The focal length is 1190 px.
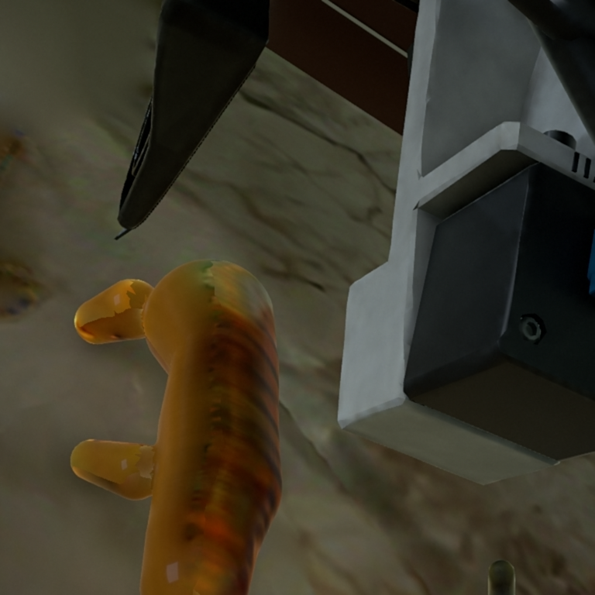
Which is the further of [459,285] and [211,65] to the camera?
[211,65]

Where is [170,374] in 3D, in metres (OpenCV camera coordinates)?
(-0.033, 0.020, 0.305)

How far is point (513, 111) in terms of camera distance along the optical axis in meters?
0.189

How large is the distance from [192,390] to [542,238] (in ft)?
0.496

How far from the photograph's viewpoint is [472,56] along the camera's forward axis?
0.619ft

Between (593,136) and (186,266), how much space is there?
19.1 centimetres

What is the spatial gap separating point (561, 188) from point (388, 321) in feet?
0.109

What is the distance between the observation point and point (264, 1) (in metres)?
0.221

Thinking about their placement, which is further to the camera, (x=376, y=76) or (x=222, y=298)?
(x=376, y=76)

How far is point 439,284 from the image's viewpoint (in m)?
0.168

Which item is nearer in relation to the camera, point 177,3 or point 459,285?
point 459,285

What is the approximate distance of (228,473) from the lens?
0.881ft

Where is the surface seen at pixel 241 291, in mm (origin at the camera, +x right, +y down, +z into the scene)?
(-15, -2, 318)

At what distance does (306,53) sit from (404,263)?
42.86 inches

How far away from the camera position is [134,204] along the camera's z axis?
0.262 metres

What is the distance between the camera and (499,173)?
16.4 cm

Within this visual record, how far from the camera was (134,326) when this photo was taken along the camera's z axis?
33.2cm
